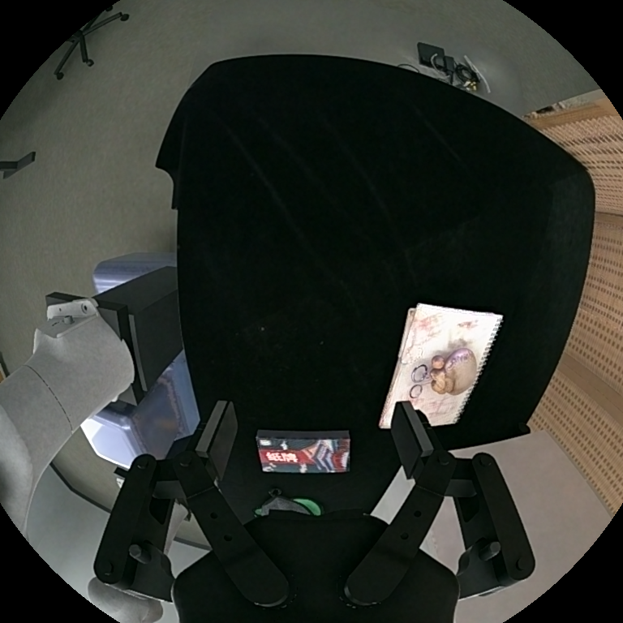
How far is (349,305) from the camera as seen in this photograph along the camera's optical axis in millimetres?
298

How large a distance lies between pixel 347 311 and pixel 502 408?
39.0 cm

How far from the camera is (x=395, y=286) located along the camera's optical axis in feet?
0.952

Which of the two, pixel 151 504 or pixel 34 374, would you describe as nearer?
pixel 151 504

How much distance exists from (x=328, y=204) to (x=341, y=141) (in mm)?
76

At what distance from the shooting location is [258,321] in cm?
30.5

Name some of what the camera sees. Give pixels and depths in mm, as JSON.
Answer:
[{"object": "beige plush keychain", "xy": [457, 369], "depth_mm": 280}]

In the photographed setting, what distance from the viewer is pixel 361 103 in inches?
8.46

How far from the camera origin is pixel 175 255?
2.593ft

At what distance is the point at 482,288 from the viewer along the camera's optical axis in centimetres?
29.0

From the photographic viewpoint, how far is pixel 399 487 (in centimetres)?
32.2

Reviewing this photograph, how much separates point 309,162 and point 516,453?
0.569 meters

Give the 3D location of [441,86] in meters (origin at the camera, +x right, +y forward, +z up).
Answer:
(0.165, 0.198, 0.286)

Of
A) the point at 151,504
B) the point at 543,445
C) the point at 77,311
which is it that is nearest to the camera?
the point at 151,504

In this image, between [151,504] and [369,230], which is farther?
[369,230]

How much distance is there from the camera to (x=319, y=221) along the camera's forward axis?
265mm

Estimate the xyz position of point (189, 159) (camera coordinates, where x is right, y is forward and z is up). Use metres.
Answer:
(-0.144, 0.235, 0.179)

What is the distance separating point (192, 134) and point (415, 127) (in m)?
0.263
